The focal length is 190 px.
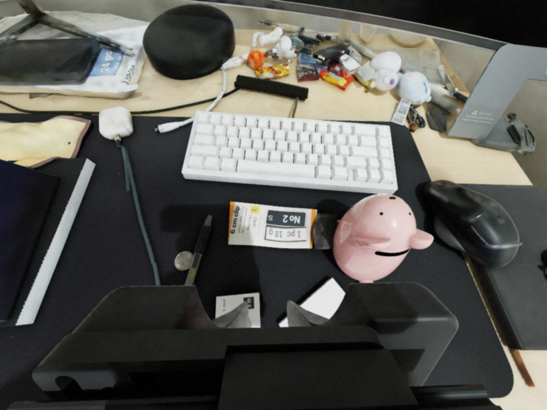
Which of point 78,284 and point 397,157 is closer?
point 78,284

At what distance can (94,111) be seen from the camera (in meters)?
0.353

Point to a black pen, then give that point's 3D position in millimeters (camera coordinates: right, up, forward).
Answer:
[204, 233], at (-91, -38, 253)

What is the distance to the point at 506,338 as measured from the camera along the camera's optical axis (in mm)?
221

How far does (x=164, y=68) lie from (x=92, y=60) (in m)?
0.141

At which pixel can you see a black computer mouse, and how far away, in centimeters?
(487, 241), 22.8 centimeters

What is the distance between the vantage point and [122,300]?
1.64 inches

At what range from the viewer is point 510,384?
0.674ft

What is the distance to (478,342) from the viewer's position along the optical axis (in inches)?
8.69

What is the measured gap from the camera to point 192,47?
37.5 cm

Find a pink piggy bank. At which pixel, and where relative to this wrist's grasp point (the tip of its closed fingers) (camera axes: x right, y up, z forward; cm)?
(376, 241), offset (9.7, 4.5, 2.4)

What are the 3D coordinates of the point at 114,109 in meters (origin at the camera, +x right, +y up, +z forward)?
(-0.271, 0.162, 0.326)

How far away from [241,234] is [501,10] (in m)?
0.520

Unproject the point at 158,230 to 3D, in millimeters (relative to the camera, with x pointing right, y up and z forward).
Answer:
(-158, -36, 263)

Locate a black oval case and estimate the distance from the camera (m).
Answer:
[194,37], 0.382 m

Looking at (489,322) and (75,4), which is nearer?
(489,322)

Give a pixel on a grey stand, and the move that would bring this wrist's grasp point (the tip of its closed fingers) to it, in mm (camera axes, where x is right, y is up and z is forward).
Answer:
(503, 134), offset (429, 208, 207)

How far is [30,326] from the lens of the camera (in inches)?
8.35

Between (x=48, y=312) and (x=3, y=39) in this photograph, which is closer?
(x=48, y=312)

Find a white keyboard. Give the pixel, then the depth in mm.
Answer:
(257, 149), 296 mm

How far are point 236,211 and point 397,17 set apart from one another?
438 mm

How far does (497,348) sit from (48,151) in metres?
0.667

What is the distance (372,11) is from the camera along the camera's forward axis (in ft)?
1.113
